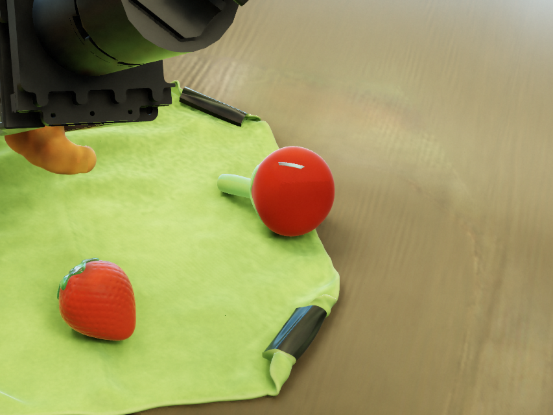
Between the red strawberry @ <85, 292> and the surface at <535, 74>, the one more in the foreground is the red strawberry @ <85, 292>.
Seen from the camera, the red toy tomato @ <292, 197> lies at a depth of 83.5 cm.
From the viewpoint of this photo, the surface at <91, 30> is 63.0 cm away.
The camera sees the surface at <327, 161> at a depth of 93.8 cm.
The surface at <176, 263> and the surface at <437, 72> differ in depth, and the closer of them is the surface at <176, 263>.
